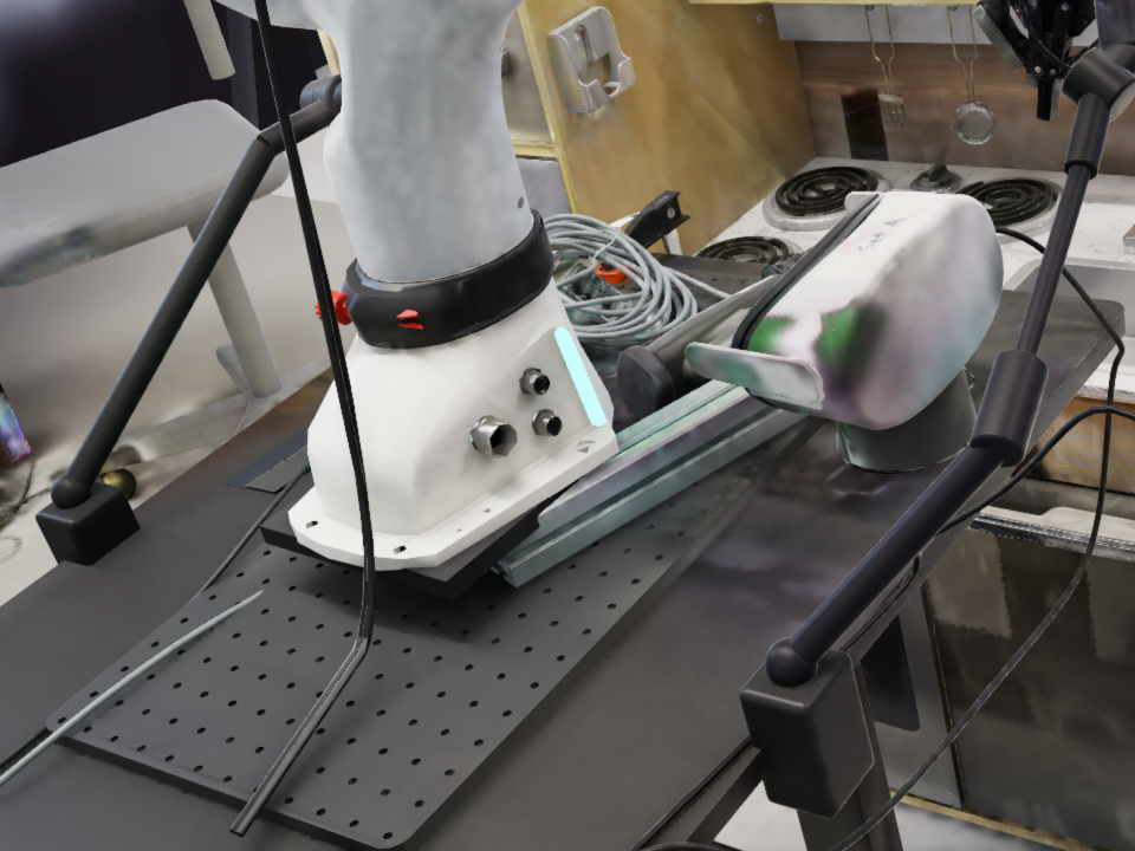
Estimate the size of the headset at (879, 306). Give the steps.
Real size ≈ 18.3 cm
Opposite edges: (773, 407), (984, 208)
Size in the image = sqrt((984 - 773)^2 + (407 - 208)^2) = 290 px
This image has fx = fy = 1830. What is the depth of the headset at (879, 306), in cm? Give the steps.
Depth = focal length * real size / size in the image = 1830 * 18.3 / 290 = 115.5 cm
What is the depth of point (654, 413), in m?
1.190
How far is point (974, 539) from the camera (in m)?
1.652
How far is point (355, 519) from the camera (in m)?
1.106
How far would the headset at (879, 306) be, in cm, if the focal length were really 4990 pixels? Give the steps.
Depth = focal length * real size / size in the image = 4990 * 18.3 / 290 = 314.9 cm
